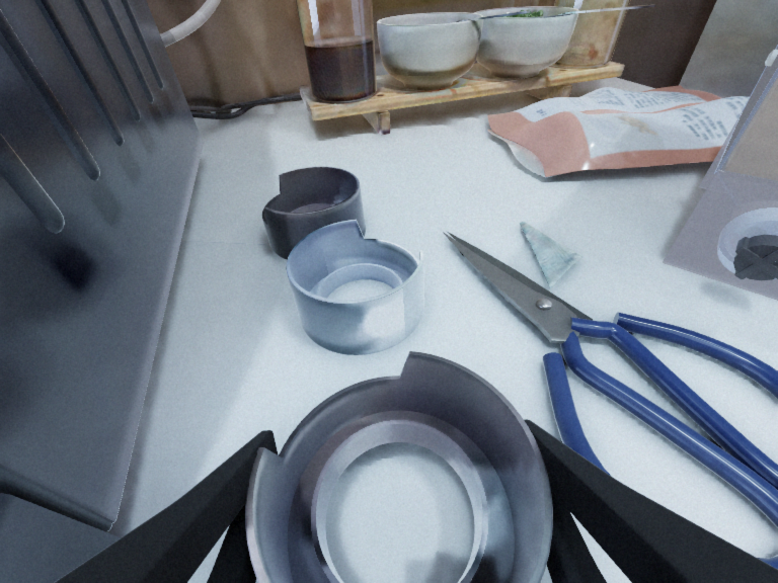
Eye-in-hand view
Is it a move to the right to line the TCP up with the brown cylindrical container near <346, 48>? no
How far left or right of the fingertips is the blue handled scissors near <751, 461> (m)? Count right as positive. +0.13
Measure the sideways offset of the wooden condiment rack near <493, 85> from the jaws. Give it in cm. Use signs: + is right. +13
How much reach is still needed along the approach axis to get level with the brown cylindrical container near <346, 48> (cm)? 33
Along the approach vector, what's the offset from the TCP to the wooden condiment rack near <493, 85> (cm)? 40
